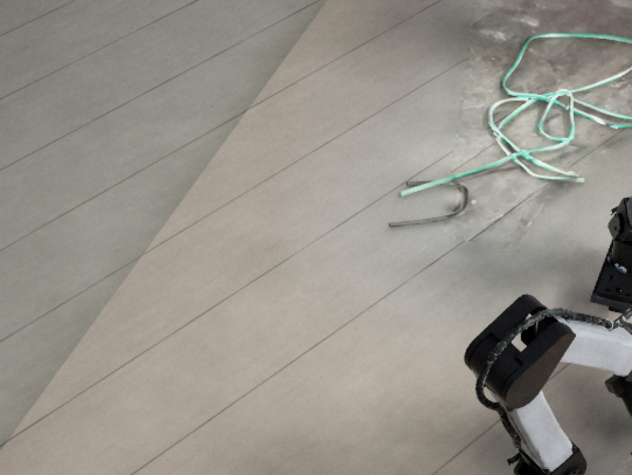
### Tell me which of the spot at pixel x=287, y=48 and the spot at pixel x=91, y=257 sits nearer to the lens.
the spot at pixel x=91, y=257

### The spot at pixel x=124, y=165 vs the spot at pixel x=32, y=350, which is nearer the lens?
the spot at pixel x=32, y=350

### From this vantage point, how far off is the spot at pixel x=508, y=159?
3.19 m

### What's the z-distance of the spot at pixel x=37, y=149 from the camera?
3.23 m

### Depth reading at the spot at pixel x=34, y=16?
3.63 m

